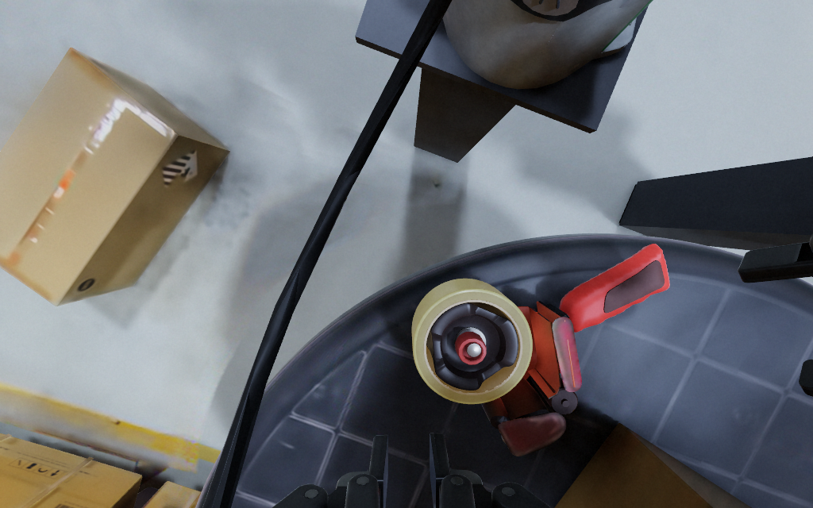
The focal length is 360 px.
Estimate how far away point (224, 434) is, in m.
1.106
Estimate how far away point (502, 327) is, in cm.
29.4
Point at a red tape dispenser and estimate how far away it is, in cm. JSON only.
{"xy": [522, 437], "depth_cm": 29.9}
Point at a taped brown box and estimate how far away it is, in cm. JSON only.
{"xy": [104, 161], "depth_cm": 79.6}
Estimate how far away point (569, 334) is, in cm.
29.2
